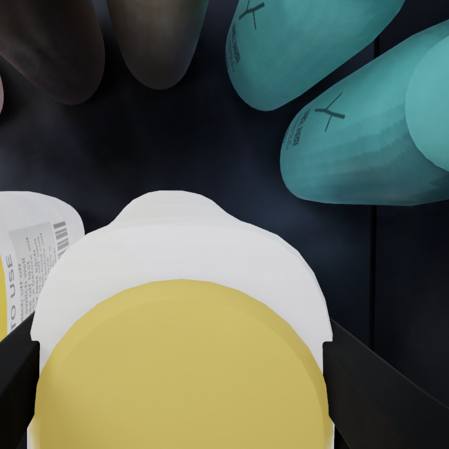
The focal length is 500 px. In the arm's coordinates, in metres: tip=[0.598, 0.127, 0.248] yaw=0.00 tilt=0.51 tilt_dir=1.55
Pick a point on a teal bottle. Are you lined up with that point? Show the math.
Teal bottle: pixel (325, 143)
Going straight down, the gripper lands at: (164, 235)
Gap right in the picture: about 0.064 m
Gap up in the picture: about 0.044 m
Picture right, in the arm's axes = (cos(yaw), sin(yaw)) = (cos(0.00), sin(0.00)) = (1.000, 0.000)
Picture up, in the arm's axes = (-sin(yaw), cos(yaw)) = (0.000, 1.000)
Move = gap right * picture right + gap up * picture up = 0.064 * (1.000, 0.000) + 0.044 * (0.000, 1.000) = (0.064, 0.044) m
Goal = tip + move = (0.598, 0.127) + (0.064, 0.044) = (0.662, 0.171) m
Distance to move = sqrt(0.064^2 + 0.044^2) = 0.078 m
Lined up (within 0.02 m)? 0.078 >= 0.02, so no
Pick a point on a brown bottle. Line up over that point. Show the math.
Brown bottle: pixel (39, 45)
Going straight down, the gripper lands at: (164, 235)
Gap right in the picture: about -0.044 m
Gap up in the picture: about 0.074 m
Picture right, in the arm's axes = (cos(yaw), sin(yaw)) = (cos(0.00), sin(0.00)) = (1.000, 0.000)
Picture up, in the arm's axes = (-sin(yaw), cos(yaw)) = (0.000, 1.000)
Move = gap right * picture right + gap up * picture up = -0.044 * (1.000, 0.000) + 0.074 * (0.000, 1.000) = (-0.044, 0.074) m
Goal = tip + move = (0.598, 0.127) + (-0.044, 0.074) = (0.554, 0.201) m
Distance to move = sqrt((-0.044)^2 + 0.074^2) = 0.086 m
Already lined up (within 0.02 m)? 0.086 >= 0.02, so no
